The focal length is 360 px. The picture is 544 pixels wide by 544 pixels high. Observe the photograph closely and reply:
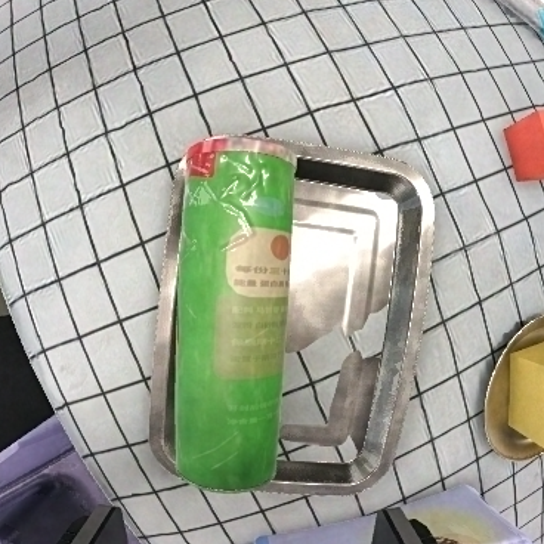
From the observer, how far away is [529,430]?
0.747ft

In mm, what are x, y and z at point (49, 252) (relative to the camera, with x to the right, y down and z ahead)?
(-173, -16, 247)

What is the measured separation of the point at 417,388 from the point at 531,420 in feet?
0.354

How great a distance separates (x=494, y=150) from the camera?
0.863ft

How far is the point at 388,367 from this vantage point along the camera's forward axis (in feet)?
0.822

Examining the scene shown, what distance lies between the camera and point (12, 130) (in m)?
0.247

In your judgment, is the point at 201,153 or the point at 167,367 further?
the point at 167,367

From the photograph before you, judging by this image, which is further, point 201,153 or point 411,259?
point 411,259

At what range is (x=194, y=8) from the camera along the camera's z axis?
25.3 cm

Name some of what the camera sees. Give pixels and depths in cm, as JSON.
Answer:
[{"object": "green can", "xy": [232, 389], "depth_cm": 18.5}, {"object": "metal tray", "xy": [331, 221], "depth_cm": 25.5}, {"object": "plate", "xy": [495, 419], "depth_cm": 26.0}]

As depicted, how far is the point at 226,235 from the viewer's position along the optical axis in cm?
18.5

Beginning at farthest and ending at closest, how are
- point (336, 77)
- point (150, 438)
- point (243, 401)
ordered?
1. point (336, 77)
2. point (150, 438)
3. point (243, 401)

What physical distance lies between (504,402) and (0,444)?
482mm

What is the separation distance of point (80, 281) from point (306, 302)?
0.551 feet

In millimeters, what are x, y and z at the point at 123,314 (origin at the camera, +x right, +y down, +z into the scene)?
(-108, 31, 248)

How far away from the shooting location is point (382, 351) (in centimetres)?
25.6

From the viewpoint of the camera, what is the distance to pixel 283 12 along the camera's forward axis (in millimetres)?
254

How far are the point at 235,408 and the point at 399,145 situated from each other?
0.716 ft
